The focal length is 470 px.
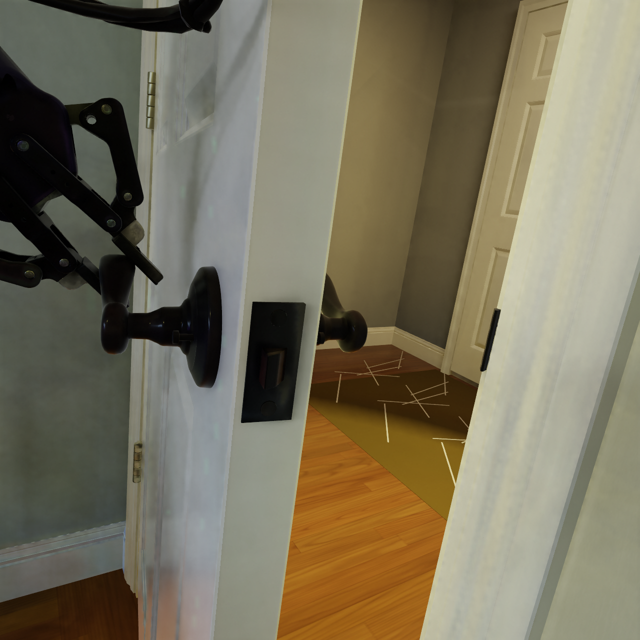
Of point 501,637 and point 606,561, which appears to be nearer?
point 606,561

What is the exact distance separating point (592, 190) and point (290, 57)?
0.135m

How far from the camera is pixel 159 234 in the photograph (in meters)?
0.653

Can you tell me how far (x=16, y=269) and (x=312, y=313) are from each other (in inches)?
7.03

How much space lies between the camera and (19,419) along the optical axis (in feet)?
3.200

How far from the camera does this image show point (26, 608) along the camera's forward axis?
3.446 feet

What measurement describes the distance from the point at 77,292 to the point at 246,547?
885 mm

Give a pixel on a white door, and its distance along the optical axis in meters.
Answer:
(227, 363), 0.210 meters

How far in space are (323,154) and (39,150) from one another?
6.41 inches

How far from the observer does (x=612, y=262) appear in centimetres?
18.9

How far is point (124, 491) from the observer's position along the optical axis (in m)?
1.145

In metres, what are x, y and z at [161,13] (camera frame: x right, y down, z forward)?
(-0.060, -0.115, 0.176)

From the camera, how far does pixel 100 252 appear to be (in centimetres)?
96.2

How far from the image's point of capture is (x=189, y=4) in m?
0.165

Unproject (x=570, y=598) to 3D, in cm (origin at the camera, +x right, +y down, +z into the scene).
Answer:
(11.9, 13.2, 22.2)

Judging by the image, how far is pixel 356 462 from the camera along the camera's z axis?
5.985 feet

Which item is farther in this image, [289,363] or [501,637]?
[501,637]

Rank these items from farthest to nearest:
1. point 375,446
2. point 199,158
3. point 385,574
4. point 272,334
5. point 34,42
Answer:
1. point 375,446
2. point 385,574
3. point 34,42
4. point 199,158
5. point 272,334
